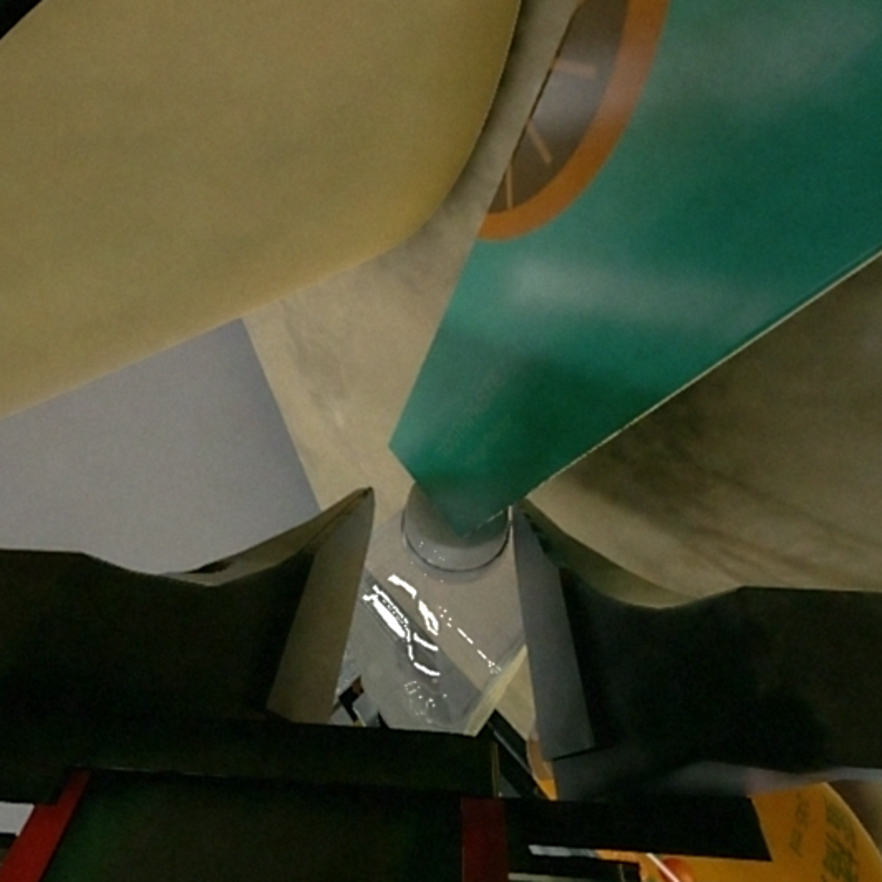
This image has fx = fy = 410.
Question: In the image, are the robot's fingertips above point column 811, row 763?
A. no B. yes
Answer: B. yes

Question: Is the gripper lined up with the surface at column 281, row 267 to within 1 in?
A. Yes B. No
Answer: B. No

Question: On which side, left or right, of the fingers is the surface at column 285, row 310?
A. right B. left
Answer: B. left

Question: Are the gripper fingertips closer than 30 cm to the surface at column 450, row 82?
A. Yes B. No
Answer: A. Yes

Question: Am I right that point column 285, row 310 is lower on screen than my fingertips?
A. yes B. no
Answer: B. no

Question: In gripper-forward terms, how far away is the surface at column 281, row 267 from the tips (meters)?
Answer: 0.008 m

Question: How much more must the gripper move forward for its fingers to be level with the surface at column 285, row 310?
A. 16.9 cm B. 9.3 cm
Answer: A. 16.9 cm

